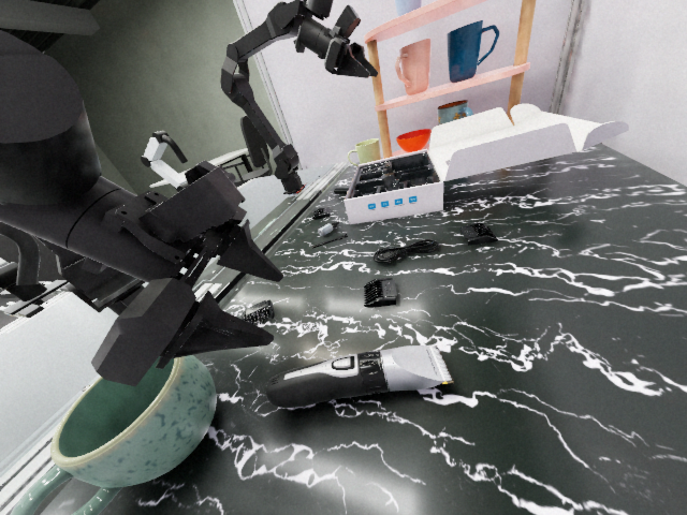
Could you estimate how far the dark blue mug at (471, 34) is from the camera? Depth: 57.5 cm.
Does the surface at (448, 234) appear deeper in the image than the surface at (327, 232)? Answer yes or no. No
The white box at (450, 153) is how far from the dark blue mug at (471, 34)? Somewhere around 30.7 cm.
